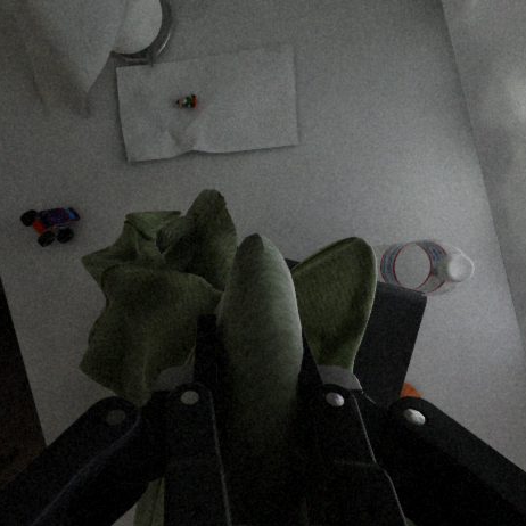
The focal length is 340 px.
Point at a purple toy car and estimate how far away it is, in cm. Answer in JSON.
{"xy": [30, 218], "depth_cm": 49.5}
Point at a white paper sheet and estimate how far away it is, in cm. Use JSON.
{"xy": [243, 87], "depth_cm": 52.7}
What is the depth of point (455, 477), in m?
0.072
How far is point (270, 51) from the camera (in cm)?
52.2
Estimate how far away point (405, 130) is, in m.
0.515
